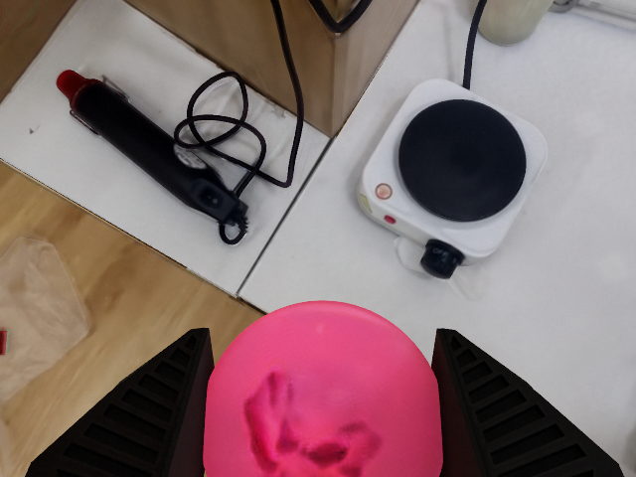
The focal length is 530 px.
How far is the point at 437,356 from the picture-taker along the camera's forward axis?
0.411 ft

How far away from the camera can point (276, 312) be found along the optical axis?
0.424ft

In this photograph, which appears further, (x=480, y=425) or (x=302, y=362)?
(x=302, y=362)

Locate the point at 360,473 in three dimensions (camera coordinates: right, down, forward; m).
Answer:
(0.010, 0.054, 0.120)

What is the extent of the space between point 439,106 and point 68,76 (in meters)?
0.34

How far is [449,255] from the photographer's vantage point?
435 millimetres

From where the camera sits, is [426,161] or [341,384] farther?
[426,161]

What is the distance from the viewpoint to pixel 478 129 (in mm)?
442

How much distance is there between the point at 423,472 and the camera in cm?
12.0

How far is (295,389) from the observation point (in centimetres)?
12.7

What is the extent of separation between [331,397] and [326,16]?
25.3 cm

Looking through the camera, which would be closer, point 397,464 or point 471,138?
point 397,464

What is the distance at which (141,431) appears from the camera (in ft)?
0.34

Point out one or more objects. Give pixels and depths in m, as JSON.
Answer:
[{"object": "black heat gun", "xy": [117, 114], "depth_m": 0.472}, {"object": "white hot plate", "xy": [445, 214], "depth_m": 0.426}]

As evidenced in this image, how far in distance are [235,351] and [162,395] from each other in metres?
0.02

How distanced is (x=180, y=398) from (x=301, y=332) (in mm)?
33

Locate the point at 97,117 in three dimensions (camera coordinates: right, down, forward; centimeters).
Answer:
(-19.8, -10.9, 47.4)

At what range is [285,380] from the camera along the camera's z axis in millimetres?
125
